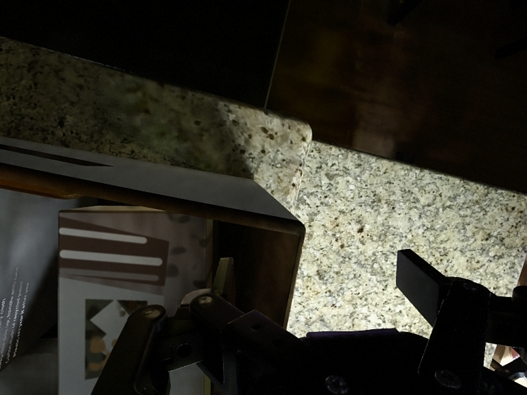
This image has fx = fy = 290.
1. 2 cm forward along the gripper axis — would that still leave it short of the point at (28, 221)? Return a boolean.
true
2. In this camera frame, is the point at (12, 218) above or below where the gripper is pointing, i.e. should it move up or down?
Shift up.
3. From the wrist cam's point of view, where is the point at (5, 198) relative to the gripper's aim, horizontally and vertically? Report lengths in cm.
Needs 17.3 cm to the left and 3.5 cm up to point at the point at (5, 198).
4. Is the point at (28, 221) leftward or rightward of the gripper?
I'm going with left.
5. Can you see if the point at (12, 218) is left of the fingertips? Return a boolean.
true
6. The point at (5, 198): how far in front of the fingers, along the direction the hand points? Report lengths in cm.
Estimated 1.2 cm.
